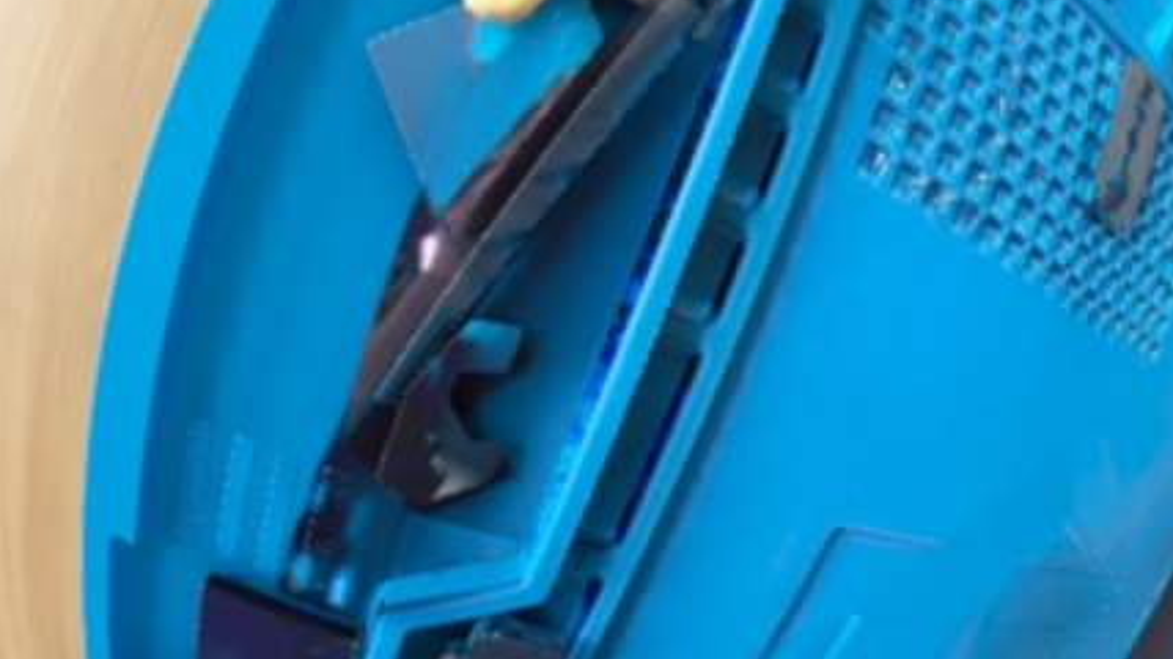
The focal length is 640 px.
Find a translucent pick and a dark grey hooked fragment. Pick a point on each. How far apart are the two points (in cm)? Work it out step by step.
Translucent pick: pixel (484, 108), depth ≈ 8.0 cm
Dark grey hooked fragment: pixel (427, 429), depth ≈ 8.7 cm
Gap in the image plane ≈ 4.5 cm
Depth gap = 8.7 - 8.0 = 0.7 cm
Straight-line distance = sqrt(gap in the image plane^2 + depth gap^2) = sqrt(4.5^2 + 0.7^2) = 4.6 cm
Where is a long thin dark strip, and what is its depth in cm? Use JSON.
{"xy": [594, 124], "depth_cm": 8.2}
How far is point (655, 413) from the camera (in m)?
0.10
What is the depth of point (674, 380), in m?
0.10
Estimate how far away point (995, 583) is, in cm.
12.8
